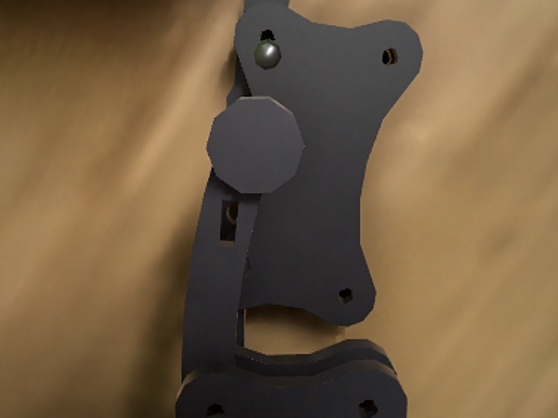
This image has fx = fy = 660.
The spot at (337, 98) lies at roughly 10.3cm from the camera.
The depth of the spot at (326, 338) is 12.2cm.
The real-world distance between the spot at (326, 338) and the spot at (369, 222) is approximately 2.3cm.
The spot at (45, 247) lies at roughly 12.1cm from the camera.
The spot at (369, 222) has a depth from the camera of 11.8cm.
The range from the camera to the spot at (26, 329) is 12.4cm.
